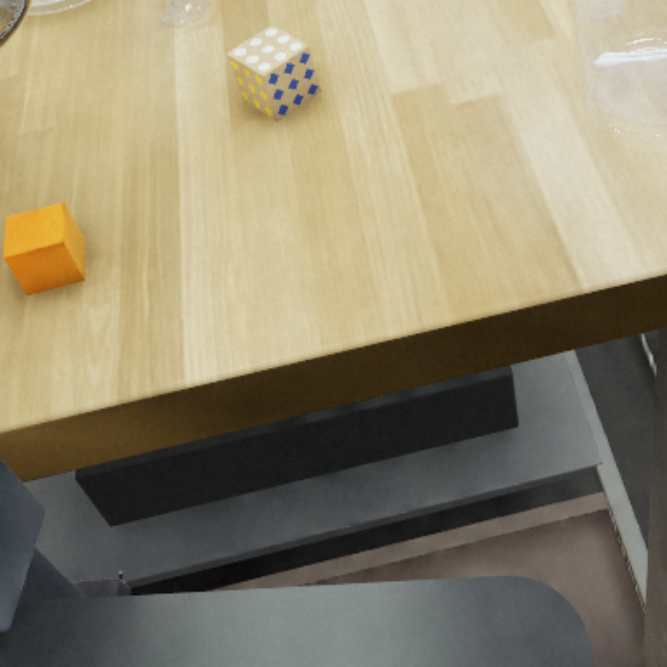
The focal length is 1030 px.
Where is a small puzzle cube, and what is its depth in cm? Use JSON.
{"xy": [261, 60], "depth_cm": 49.9}
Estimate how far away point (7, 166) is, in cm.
51.2
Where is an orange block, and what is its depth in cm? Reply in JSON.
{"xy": [44, 250], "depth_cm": 43.2}
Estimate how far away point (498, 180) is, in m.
0.464
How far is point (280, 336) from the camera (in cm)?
41.6
